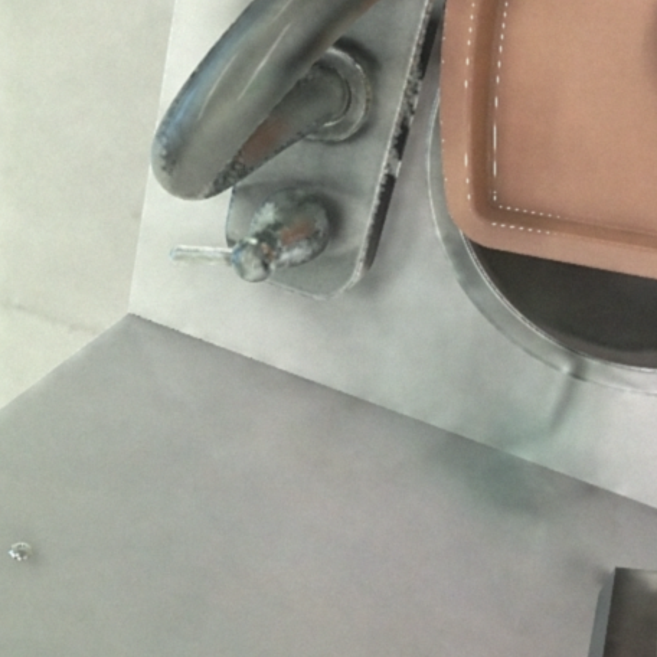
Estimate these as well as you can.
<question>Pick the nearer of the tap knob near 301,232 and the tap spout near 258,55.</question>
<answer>The tap spout, I think.</answer>
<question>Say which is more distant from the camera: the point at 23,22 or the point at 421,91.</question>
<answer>The point at 23,22.</answer>
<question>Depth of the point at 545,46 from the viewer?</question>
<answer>Around 0.360 m.</answer>
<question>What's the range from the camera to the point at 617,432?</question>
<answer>0.408 m.</answer>
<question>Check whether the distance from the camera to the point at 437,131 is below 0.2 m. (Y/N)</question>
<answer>N</answer>
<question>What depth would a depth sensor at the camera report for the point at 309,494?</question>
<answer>The depth is 0.373 m.</answer>
